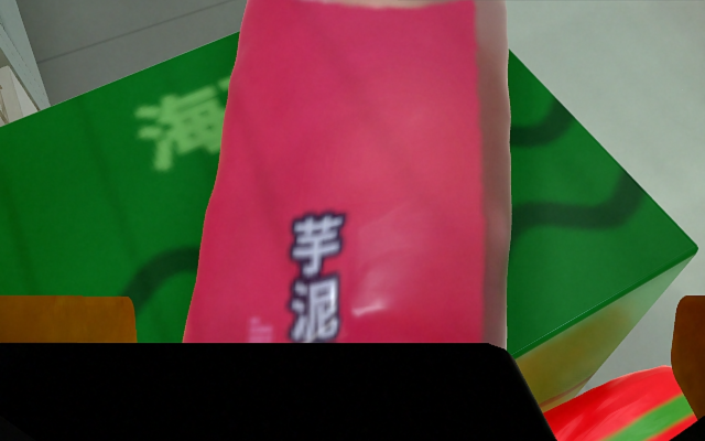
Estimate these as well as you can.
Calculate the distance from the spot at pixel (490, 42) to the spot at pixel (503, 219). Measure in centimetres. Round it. Roughly 6 centimetres in a straight line.
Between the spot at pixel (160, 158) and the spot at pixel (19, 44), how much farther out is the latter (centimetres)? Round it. Looks like 42 centimetres.
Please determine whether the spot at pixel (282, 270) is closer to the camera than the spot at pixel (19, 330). No.
